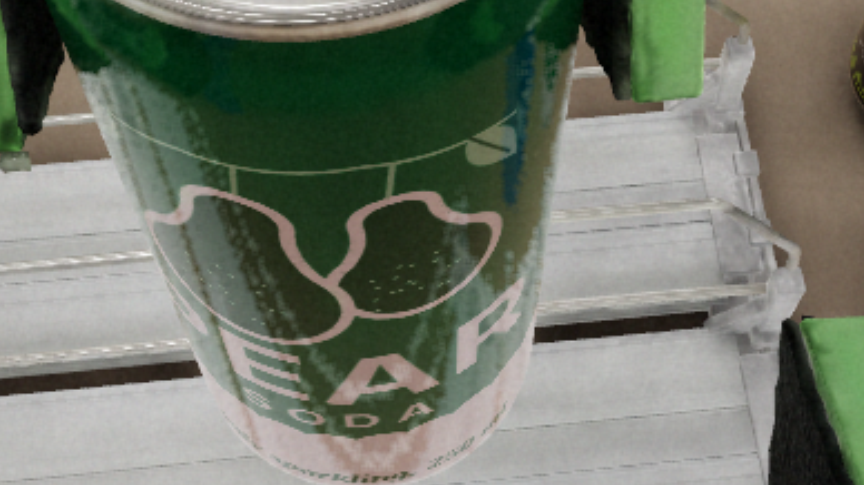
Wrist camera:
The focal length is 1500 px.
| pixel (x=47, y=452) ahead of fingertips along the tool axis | 199 mm |
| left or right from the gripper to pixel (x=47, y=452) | left |
